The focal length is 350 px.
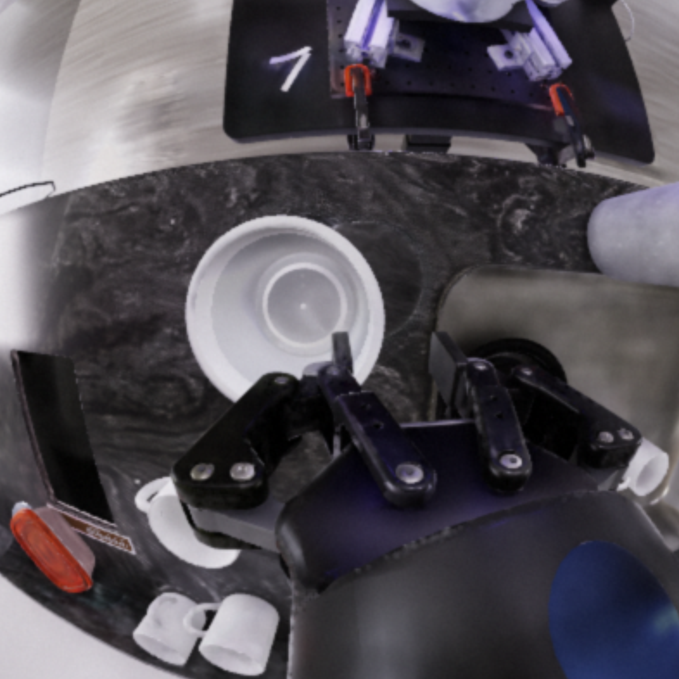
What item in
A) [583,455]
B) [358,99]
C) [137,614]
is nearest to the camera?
[583,455]

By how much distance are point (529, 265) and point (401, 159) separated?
0.129 meters

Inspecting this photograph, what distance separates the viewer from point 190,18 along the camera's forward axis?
3.050ft

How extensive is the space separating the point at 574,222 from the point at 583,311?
201 millimetres

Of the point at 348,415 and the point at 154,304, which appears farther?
the point at 154,304

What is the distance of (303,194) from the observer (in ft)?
0.827

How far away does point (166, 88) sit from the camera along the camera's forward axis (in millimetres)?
1011

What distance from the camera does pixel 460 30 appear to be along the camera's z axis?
0.966 ft

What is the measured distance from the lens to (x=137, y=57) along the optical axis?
981 millimetres

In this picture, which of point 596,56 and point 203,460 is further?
point 596,56

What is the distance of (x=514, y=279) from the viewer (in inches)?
14.84

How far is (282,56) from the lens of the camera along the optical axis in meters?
0.330

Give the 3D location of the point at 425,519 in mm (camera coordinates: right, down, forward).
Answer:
(19, 38, 67)

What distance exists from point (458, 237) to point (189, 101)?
4.258 ft

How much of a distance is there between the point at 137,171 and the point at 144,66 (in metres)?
0.510

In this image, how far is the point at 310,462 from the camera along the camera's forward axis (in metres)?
0.298

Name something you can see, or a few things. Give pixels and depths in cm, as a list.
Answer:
- food container (66,529): 35.2 cm
- white mug (228,634): 27.7 cm
- light grey tapered cylinder (653,249): 15.5 cm

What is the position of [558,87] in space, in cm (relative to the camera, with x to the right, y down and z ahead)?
(26.9, -29.3, 28.4)
